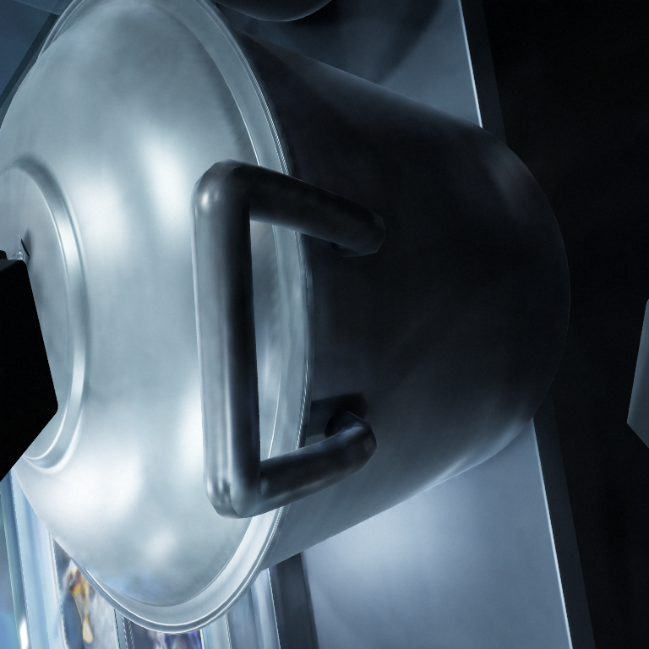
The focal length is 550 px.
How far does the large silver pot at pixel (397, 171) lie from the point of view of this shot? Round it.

28 cm

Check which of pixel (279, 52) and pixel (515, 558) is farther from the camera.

pixel (515, 558)

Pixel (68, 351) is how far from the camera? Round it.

25 cm

